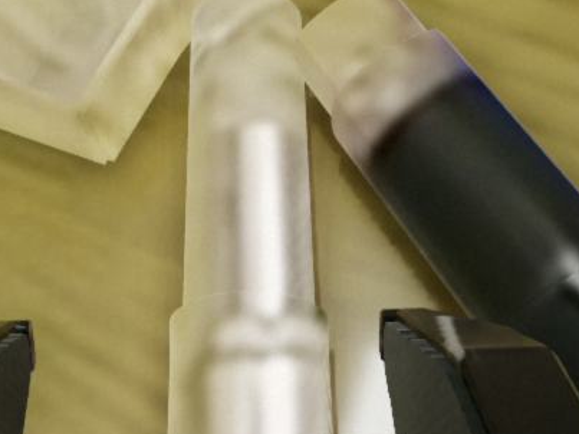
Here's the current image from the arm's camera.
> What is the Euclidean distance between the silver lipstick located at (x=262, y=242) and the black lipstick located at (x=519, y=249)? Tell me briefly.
Somewhere around 0.032 m.
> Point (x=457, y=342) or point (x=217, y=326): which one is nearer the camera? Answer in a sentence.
The closer one is point (x=457, y=342).
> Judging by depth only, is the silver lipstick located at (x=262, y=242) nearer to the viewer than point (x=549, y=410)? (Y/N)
N.
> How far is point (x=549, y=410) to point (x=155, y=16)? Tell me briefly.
Somewhere around 0.098 m.
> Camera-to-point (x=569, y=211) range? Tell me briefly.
0.121 m, roughly.
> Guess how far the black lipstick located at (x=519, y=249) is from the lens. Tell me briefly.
Roughly 0.120 m from the viewpoint.
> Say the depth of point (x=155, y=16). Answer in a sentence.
The depth is 0.147 m.
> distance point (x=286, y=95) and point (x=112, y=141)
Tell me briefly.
0.030 m or so.
